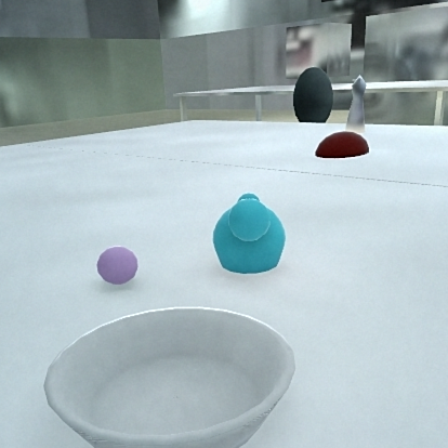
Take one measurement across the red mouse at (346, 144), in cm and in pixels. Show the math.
Physical span ≈ 7.8 cm
Opposite edges: (319, 144), (367, 144)
Span in the image = 367 - 319 = 48 px
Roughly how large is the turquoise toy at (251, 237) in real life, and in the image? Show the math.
Physical span ≈ 5.2 cm
Opposite edges: (222, 267), (275, 214)
Span in the image = √((275 - 222)² + (267 - 214)²) = 75 px
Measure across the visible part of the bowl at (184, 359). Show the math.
Physical span ≈ 9.1 cm
Opposite edges: (44, 389), (287, 389)
Span in the image = 287 - 44 = 243 px
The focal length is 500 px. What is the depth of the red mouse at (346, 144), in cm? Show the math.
Depth = focal length × physical span / span in the image = 500 × 7.8 / 48 = 81.2 cm
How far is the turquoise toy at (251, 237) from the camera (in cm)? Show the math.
Depth = focal length × physical span / span in the image = 500 × 5.2 / 75 = 34.7 cm
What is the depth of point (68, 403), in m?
0.188
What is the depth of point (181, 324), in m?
0.244
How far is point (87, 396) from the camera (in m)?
0.208
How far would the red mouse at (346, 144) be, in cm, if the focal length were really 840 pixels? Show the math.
Depth = focal length × physical span / span in the image = 840 × 7.8 / 48 = 136.5 cm
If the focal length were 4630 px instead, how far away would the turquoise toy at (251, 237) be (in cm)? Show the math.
Depth = focal length × physical span / span in the image = 4630 × 5.2 / 75 = 321.0 cm
